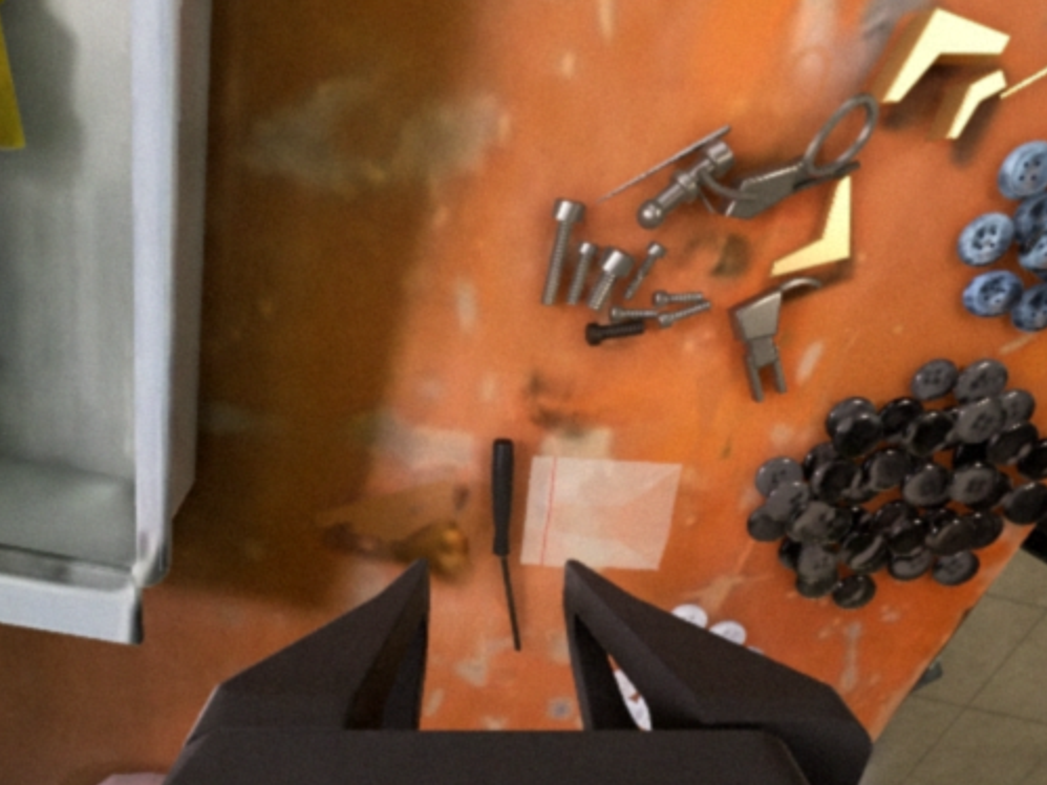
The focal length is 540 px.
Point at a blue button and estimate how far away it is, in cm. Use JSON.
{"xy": [993, 292], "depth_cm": 15.9}
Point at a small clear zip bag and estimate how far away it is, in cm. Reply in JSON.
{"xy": [582, 513], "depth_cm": 18.1}
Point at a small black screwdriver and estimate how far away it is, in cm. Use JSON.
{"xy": [502, 477], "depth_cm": 17.6}
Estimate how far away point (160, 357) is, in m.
0.122
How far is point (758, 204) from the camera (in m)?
0.145
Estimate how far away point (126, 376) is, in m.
0.167
